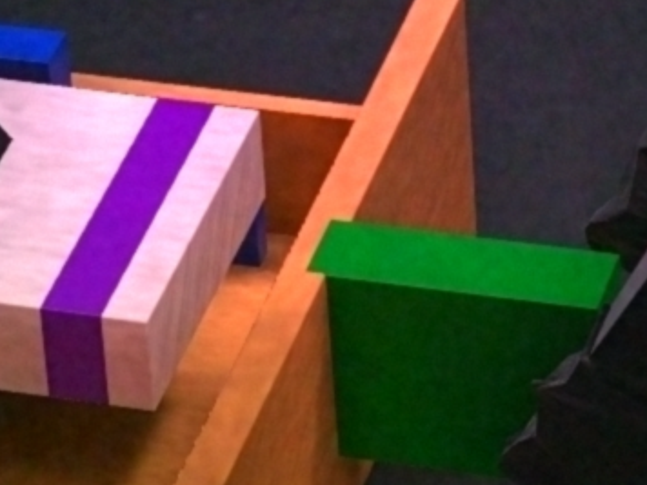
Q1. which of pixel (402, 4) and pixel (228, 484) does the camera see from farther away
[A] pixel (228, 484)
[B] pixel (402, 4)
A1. B

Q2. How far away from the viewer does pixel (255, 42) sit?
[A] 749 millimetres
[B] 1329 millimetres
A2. A

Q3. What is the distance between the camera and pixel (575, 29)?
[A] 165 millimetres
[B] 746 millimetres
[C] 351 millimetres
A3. B

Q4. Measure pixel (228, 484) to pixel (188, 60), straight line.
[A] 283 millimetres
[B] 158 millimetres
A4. B

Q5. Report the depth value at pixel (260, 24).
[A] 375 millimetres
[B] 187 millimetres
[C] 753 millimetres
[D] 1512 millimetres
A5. C

